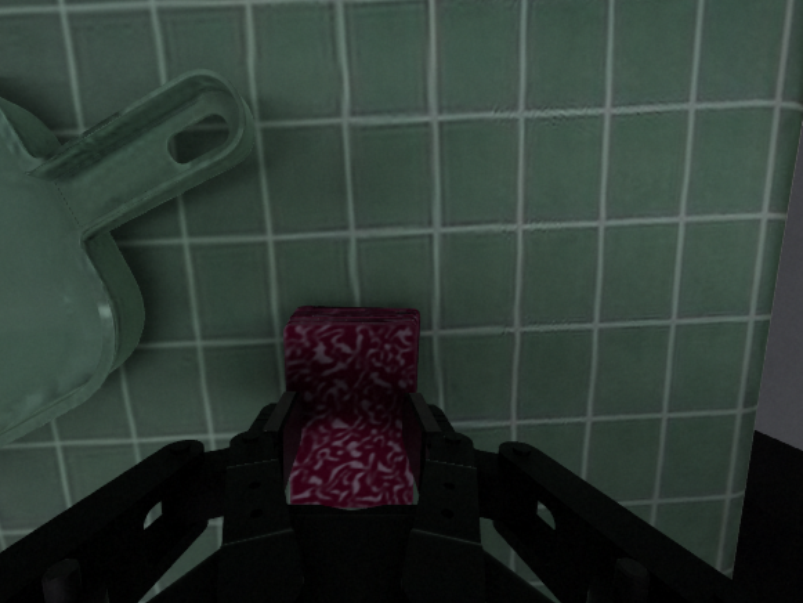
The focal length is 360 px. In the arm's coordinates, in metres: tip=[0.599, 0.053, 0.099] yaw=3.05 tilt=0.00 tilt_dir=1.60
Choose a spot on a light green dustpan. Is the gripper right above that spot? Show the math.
Light green dustpan: pixel (14, 263)
Going straight down, the gripper lands at: (352, 408)
Offset right in the image ≈ -0.153 m
Offset up in the image ≈ 0.059 m
Image right, in the arm's axes = (cos(yaw), sin(yaw)) = (cos(3.05), sin(3.05)) = (-0.996, 0.091)
Image up, in the arm's axes = (-sin(yaw), cos(yaw)) = (-0.091, -0.996)
Move = offset right * image right + offset up * image up = -0.153 * (-0.996, 0.091) + 0.059 * (-0.091, -0.996) = (0.147, -0.073) m
New position = tip + move = (0.599, 0.053) + (0.147, -0.073) = (0.746, -0.020) m
Distance to move = sqrt(0.147^2 + (-0.073)^2) = 0.164 m
Lined up (within 0.02 m)? 0.164 >= 0.02, so no
